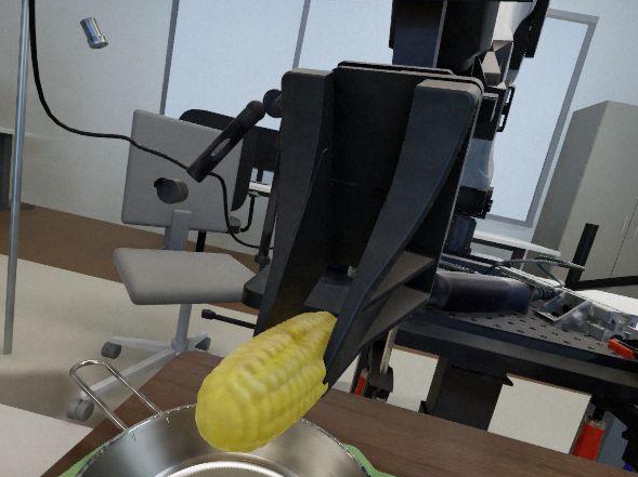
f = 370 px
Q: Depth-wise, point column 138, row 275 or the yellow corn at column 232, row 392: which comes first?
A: the yellow corn at column 232, row 392
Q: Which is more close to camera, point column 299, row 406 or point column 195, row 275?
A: point column 299, row 406
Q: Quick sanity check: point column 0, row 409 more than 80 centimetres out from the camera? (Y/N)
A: Y
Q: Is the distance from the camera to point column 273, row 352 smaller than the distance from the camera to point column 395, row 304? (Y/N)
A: Y
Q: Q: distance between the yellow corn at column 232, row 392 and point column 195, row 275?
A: 118.1 centimetres
